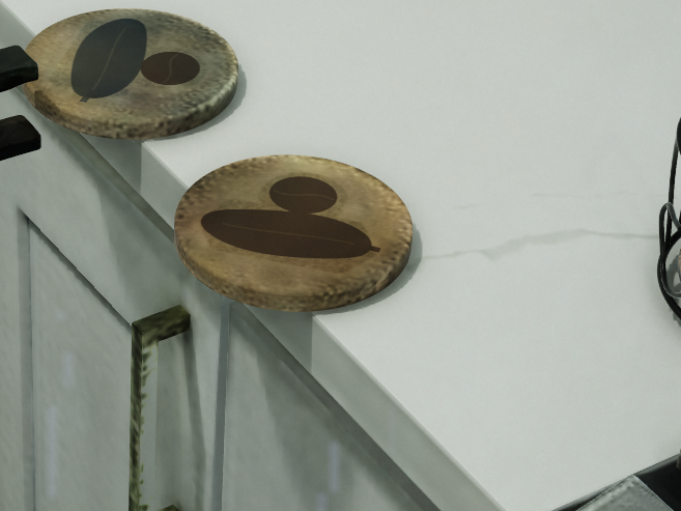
1. What is the depth value of the round coaster seen at (194, 66)?
about 38.6 inches
2. What's the z-distance of point (345, 480) from the camera?
about 35.9 inches
3. How far into the scene is point (164, 352), counting from the camera?
about 41.1 inches
4. Determine the distance from point (322, 62) to the round coaster seen at (194, 66).
about 2.6 inches
5. What's the distance from my viewpoint to point (98, 386)?
about 44.8 inches
